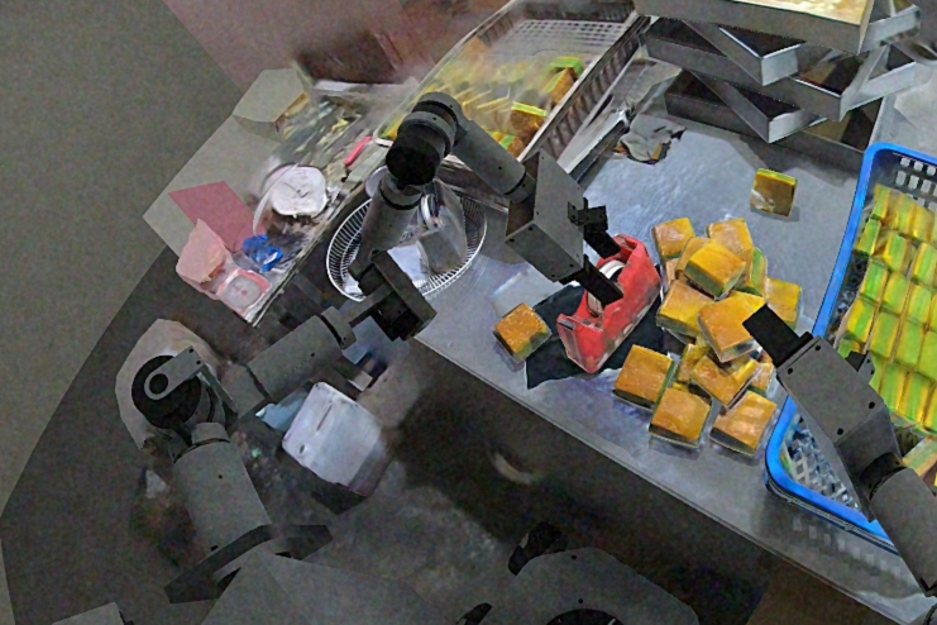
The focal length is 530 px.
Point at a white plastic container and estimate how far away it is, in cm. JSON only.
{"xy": [347, 434], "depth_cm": 165.3}
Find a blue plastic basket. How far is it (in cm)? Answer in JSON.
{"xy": [880, 175], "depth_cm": 68.0}
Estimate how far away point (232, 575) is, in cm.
43.3
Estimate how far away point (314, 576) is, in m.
0.41
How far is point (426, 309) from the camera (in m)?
0.70
